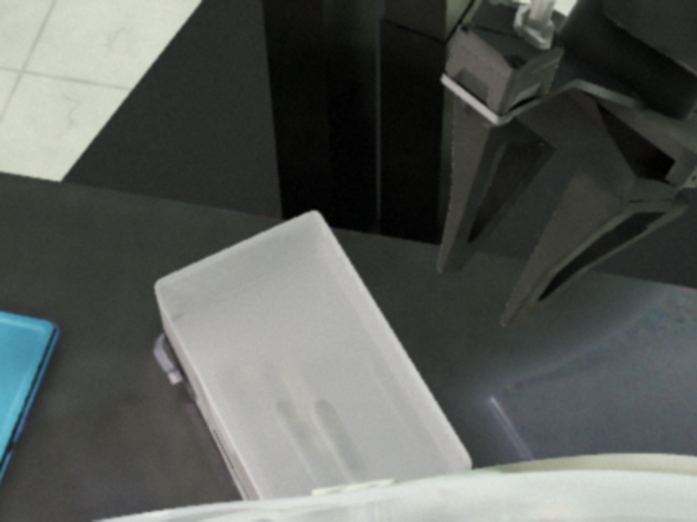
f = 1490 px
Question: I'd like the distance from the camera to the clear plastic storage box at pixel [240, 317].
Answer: 0.691 m

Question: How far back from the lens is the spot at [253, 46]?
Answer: 1.473 m

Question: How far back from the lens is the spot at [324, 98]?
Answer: 1.113 m

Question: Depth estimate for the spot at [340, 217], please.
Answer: 1.254 m

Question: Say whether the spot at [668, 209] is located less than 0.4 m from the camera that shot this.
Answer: no

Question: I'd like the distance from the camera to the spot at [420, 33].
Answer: 1.006 m

